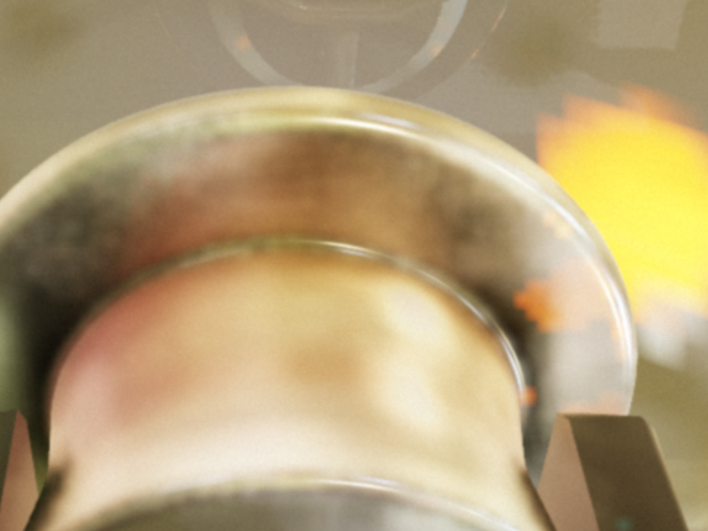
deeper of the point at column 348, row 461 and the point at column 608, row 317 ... the point at column 608, row 317
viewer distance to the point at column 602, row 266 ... 9.6cm
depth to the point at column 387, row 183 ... 9.0cm
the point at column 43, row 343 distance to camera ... 9.6cm
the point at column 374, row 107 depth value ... 8.8cm
